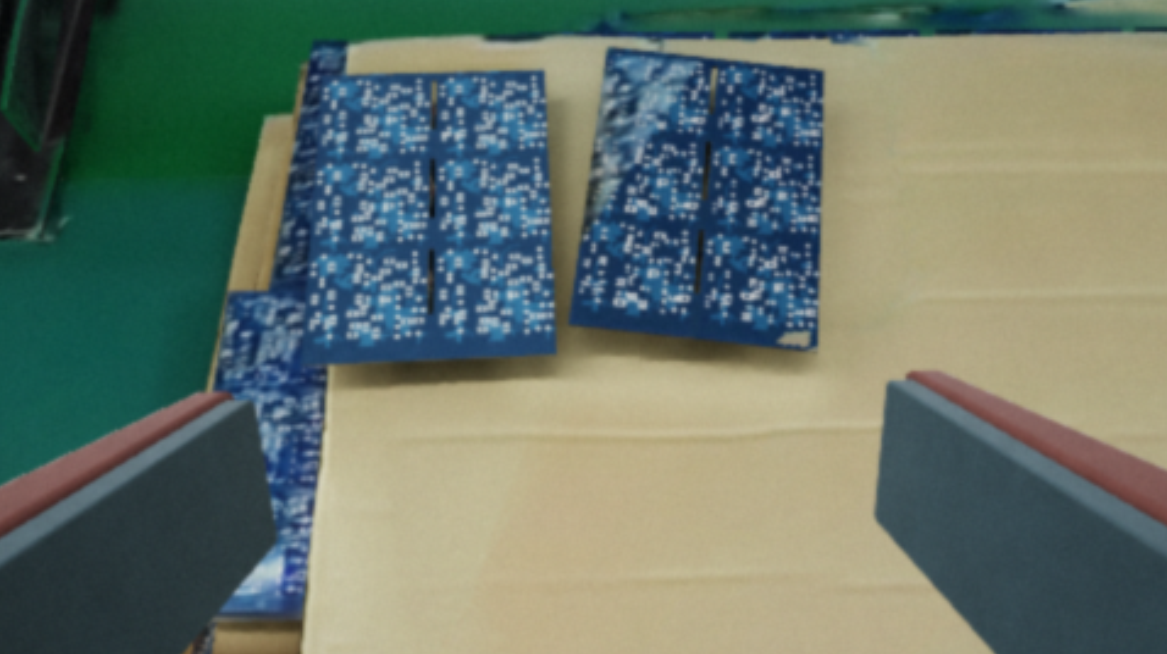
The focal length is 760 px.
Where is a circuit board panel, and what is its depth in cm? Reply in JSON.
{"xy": [484, 220], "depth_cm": 30.4}
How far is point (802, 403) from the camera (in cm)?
30.6
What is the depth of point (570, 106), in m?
0.347
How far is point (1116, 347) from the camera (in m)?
0.319
